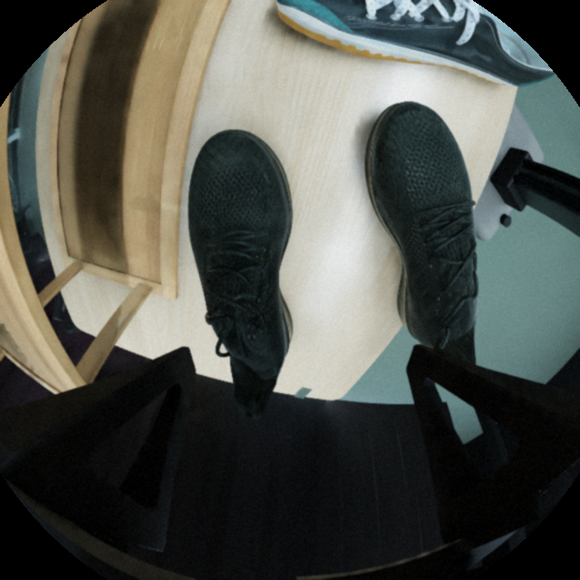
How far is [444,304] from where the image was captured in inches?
6.49

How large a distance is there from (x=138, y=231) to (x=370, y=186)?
0.256 m

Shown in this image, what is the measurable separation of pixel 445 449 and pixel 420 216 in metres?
0.158

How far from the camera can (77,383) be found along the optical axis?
100 millimetres

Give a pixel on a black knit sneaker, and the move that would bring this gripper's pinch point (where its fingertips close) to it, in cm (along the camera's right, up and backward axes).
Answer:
(425, 218), offset (9.9, 8.3, -6.7)

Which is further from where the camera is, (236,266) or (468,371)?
(236,266)

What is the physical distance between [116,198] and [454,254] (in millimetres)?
342

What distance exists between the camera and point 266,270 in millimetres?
184

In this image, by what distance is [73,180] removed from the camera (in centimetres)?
18.7

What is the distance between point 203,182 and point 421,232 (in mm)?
174

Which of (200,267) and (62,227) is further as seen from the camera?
(62,227)

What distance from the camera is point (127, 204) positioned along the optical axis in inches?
8.35

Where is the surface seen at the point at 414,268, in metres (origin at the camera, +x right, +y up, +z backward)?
(0.106, 0.018, -0.181)

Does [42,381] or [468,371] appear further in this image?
[42,381]

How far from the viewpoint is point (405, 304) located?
0.251 metres

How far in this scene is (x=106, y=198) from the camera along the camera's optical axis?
206 mm

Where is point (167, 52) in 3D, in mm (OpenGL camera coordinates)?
(-116, 224, -118)

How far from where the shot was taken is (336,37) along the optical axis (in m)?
0.104
